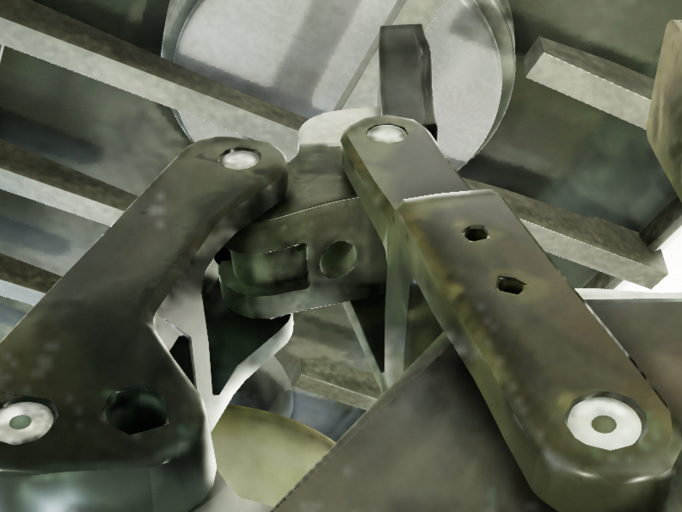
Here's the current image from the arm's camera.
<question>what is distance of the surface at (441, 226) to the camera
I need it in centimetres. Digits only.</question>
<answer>10</answer>
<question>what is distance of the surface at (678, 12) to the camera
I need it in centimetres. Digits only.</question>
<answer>34</answer>
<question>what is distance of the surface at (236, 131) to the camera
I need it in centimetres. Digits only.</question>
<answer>31</answer>
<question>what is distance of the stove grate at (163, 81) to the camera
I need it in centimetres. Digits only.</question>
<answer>30</answer>
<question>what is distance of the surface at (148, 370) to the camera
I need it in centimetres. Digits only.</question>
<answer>9</answer>
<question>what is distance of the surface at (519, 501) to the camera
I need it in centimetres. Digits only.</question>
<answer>8</answer>
